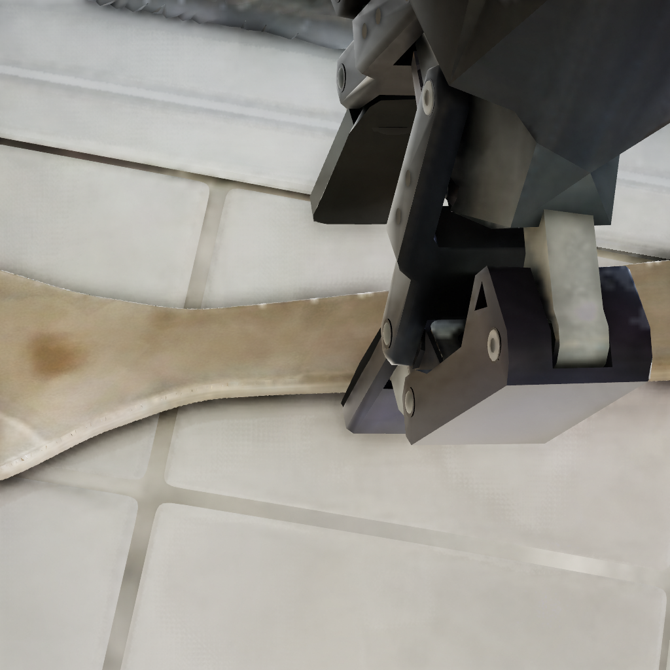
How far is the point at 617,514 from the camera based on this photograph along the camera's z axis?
0.55 metres

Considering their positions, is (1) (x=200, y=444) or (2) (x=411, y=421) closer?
(2) (x=411, y=421)

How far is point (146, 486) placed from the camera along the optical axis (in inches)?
21.58

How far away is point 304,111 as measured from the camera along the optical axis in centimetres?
60.2

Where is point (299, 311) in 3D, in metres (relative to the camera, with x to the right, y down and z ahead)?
(-0.008, -0.005, 0.560)

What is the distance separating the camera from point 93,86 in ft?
1.97

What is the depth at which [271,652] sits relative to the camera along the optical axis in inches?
20.94

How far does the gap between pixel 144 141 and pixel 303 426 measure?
0.08 m

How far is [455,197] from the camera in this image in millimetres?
467

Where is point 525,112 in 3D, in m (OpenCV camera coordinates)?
(0.031, -0.037, 0.422)

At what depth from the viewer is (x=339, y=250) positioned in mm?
578

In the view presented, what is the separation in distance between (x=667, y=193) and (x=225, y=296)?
0.10m

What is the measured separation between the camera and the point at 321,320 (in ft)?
1.83

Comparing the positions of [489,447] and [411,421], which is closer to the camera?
[411,421]

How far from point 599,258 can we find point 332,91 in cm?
7.6

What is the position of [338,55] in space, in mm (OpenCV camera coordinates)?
(1, -66, 610)

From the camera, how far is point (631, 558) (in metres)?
0.55

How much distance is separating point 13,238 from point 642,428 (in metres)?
0.15

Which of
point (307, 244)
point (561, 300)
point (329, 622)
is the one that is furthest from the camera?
point (307, 244)

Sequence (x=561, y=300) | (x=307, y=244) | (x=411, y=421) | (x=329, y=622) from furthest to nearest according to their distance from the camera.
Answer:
1. (x=307, y=244)
2. (x=329, y=622)
3. (x=411, y=421)
4. (x=561, y=300)

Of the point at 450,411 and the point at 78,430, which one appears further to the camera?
the point at 78,430

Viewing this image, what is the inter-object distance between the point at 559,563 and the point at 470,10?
17.1 cm

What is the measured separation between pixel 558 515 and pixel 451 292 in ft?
0.29
